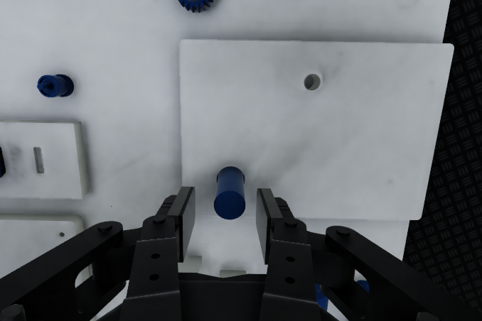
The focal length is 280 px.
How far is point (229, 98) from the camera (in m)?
0.161
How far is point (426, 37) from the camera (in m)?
0.164
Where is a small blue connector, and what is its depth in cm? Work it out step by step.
Location: (59, 87)
Endpoints: (36, 85), (73, 85)
Size in pixels = 73 - 36 = 37 px
Physical size ~ 2.1 cm
Depth = focal length * physical size / size in pixels = 280 * 2.1 / 37 = 15.9 cm
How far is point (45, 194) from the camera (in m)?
0.181
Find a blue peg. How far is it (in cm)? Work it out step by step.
Location: (231, 187)
Endpoints: (215, 193), (244, 193)
Size in pixels = 244 - 215 = 29 px
Physical size ~ 1.5 cm
Depth = focal length * physical size / size in pixels = 280 * 1.5 / 29 = 14.5 cm
